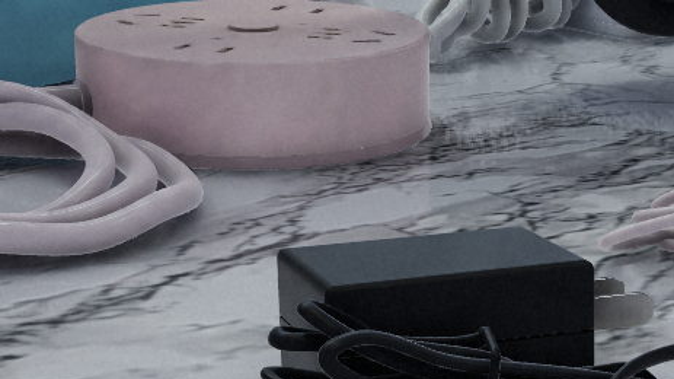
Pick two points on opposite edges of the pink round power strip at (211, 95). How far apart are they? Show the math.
Real span ≈ 12.0 cm
Opposite edges: (27, 157), (426, 24)
Apparent span = √((426 − 27)² + (157 − 24)²) = 421 px
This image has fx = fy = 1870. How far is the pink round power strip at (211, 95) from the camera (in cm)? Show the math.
Distance = focal length × real span ÷ apparent span = 1870 × 12.0 ÷ 421 = 53.3 cm
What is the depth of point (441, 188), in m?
0.48
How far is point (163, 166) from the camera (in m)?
0.47
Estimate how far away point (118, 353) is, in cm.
36.3
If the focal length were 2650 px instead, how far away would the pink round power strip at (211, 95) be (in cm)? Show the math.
Distance = focal length × real span ÷ apparent span = 2650 × 12.0 ÷ 421 = 75.5 cm
